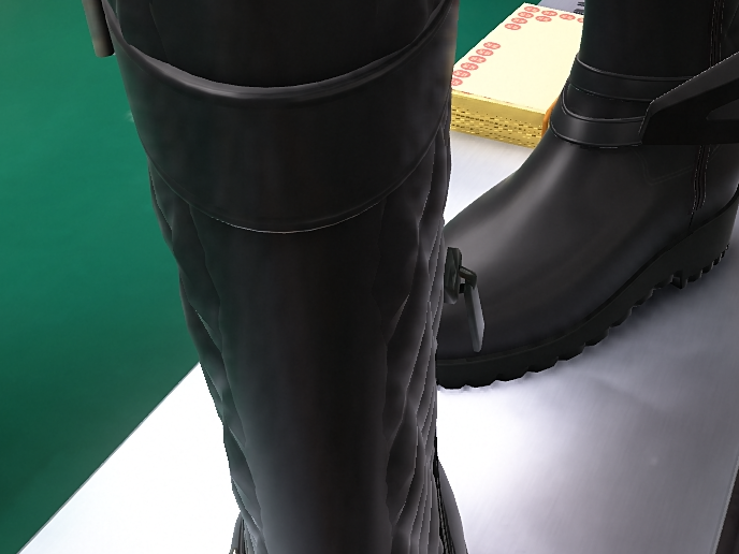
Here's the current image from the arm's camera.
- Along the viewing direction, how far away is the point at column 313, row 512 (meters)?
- 0.154 m
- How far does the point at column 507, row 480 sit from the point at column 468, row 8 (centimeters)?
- 60.9 cm
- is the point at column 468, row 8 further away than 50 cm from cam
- yep
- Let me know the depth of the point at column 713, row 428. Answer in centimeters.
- 48.1 cm
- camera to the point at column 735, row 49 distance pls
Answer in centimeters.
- 52.2 cm
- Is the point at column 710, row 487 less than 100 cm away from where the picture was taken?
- yep
